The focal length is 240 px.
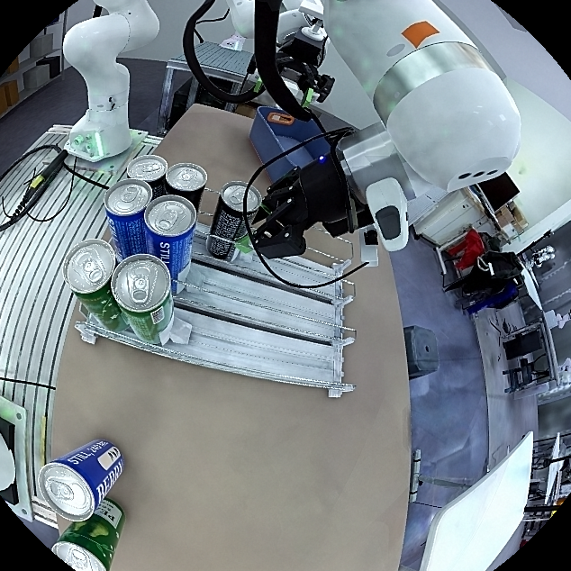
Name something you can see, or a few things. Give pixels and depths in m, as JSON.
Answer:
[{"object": "green beverage can", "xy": [152, 297], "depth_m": 0.174}, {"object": "blue beverage can", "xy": [95, 460], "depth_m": 0.128}]

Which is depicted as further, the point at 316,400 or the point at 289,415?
the point at 316,400

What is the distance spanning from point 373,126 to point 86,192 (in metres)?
0.644

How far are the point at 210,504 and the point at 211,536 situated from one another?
0.055 m

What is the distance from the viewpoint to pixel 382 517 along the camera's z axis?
275 mm

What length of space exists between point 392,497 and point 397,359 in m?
0.285

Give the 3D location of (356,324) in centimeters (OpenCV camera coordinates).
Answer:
(13.1, 7.2, 43.3)

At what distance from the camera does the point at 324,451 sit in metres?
0.305

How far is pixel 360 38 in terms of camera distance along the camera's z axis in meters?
0.090

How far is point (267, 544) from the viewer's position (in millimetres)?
202

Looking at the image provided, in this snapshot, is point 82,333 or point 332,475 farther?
point 332,475

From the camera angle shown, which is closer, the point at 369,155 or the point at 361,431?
the point at 369,155

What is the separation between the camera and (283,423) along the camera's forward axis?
303 millimetres

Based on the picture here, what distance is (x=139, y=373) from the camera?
25.3 centimetres

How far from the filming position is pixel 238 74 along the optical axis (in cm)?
113.0

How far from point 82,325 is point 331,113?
166.3cm

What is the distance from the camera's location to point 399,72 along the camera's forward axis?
0.086 metres

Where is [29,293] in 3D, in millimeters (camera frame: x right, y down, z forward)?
(-524, 15, 298)
